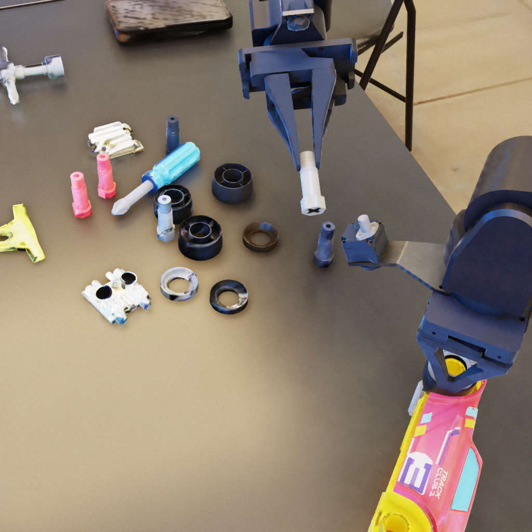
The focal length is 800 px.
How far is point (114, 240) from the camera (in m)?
0.85
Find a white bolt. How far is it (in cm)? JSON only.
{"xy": [307, 160], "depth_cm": 68.1}
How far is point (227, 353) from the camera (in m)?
0.76
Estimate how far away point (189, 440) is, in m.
0.70
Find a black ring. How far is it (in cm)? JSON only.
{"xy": [216, 290], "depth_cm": 80.7}
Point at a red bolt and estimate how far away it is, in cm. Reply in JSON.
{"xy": [78, 208], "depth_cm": 86.2}
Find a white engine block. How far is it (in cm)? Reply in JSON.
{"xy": [133, 296], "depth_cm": 78.3}
